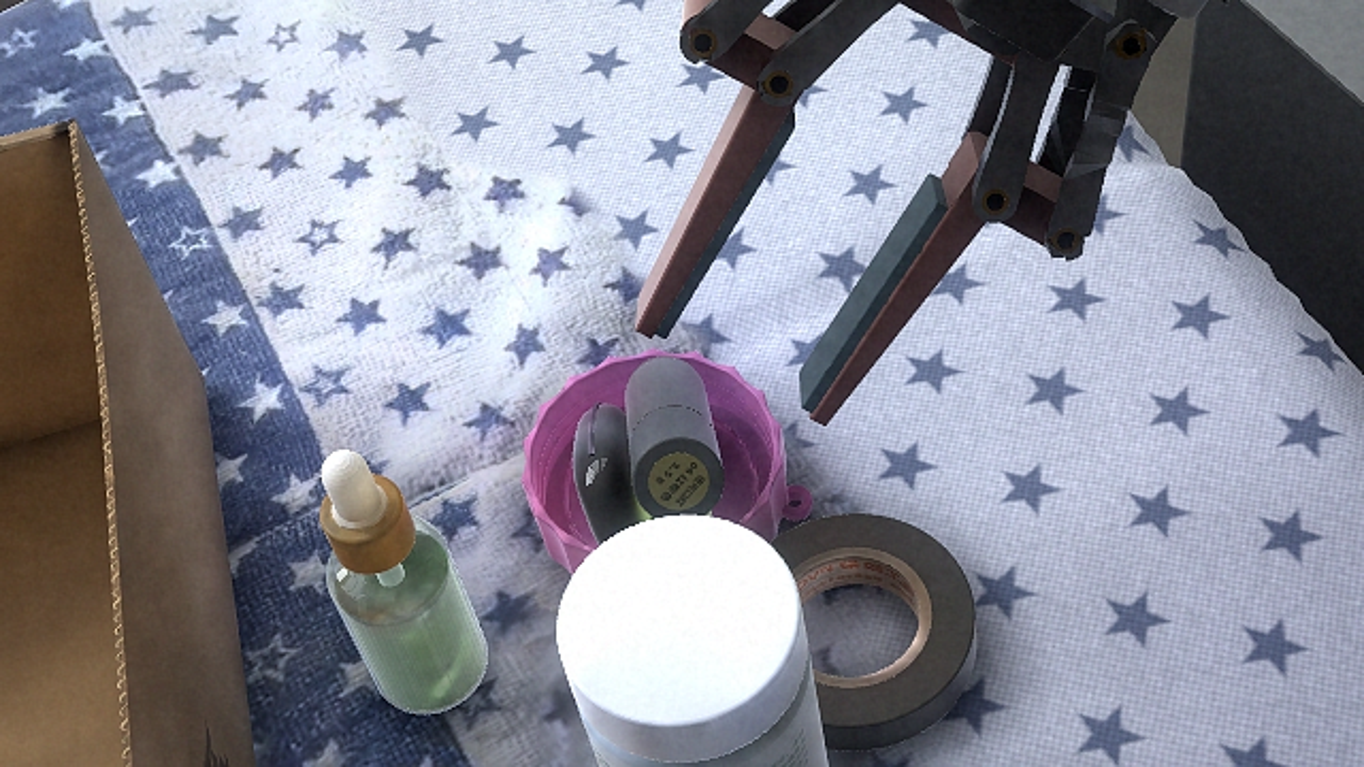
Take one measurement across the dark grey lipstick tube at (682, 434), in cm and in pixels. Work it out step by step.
Real size ≈ 2.1 cm
Endpoints: (629, 440), (715, 432)
Size in pixels = √((715 - 629)² + (440 - 432)²) = 86 px
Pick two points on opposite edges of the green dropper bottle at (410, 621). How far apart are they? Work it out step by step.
Real size ≈ 3.0 cm
Endpoints: (356, 646), (468, 595)
Size in pixels = √((468 - 356)² + (646 - 595)²) = 123 px
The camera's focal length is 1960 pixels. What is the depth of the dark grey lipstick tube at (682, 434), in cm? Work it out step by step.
Distance = focal length · real size / size in pixels = 1960 · 2.1 / 86 = 47.9 cm
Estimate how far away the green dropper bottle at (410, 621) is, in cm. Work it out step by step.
Distance = focal length · real size / size in pixels = 1960 · 3.0 / 123 = 47.8 cm
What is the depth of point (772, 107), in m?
0.42
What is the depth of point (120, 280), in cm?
49.0
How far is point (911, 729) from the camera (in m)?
0.47
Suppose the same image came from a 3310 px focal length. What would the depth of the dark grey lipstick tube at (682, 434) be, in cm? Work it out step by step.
Distance = focal length · real size / size in pixels = 3310 · 2.1 / 86 = 80.8 cm
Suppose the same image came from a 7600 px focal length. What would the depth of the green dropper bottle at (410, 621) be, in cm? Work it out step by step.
Distance = focal length · real size / size in pixels = 7600 · 3.0 / 123 = 185.4 cm
